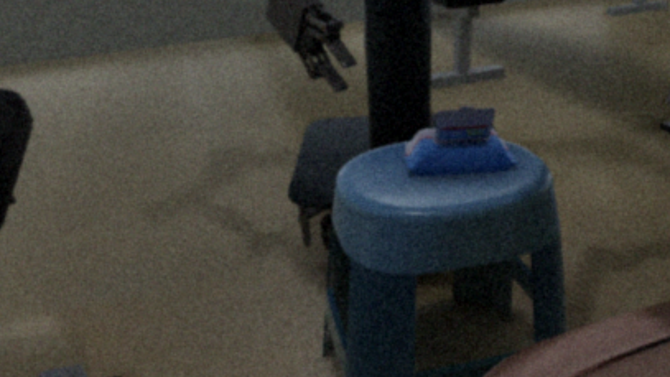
(1) Work out how far the blue plastic stool at [402, 216] is from the camera's viewpoint. (in inches) No need to be exact.
Solution: 28 inches
(2) What's the z-distance of the point at [557, 229] from the camera (inches)? No need to be exact.
Solution: 31 inches
(3) Please tell me the depth of the point at [473, 224] as seen from the camera. (in inches) No need to be exact.
Solution: 28 inches
